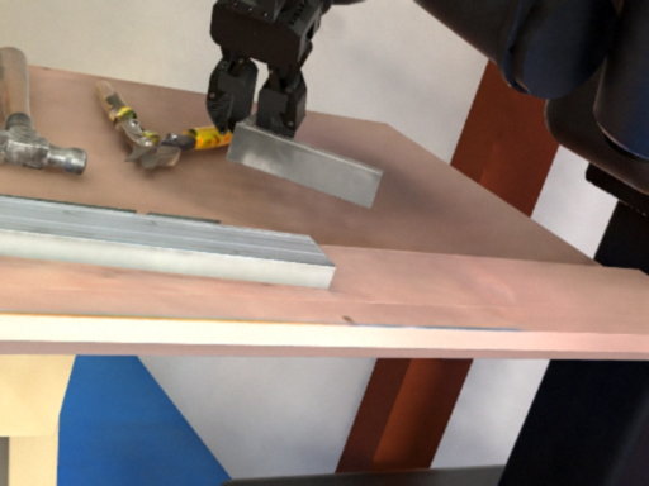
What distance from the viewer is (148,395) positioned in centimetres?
214.2

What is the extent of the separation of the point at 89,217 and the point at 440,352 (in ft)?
0.94

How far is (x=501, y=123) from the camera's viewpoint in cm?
150.8

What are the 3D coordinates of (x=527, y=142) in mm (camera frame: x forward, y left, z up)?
(1546, -266, 132)

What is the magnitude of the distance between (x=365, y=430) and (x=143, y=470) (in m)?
0.43

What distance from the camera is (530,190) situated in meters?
1.59

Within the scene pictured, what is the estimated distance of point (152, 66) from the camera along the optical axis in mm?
2305

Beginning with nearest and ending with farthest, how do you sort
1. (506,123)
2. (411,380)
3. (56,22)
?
(506,123), (411,380), (56,22)

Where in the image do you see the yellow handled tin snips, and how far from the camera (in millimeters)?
(150, 148), 1043 millimeters

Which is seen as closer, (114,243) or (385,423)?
(114,243)

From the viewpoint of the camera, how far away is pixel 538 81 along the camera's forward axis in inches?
29.67

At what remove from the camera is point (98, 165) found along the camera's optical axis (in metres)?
1.01

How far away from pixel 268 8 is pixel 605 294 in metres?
0.41

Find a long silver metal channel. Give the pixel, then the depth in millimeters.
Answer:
(249,263), 821 millimeters

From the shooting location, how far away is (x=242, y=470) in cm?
194.4

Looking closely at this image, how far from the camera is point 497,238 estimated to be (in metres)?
1.20

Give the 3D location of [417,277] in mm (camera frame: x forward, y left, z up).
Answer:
(950, -75, -28)

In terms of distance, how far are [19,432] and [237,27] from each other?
395 millimetres

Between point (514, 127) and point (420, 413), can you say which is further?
point (420, 413)
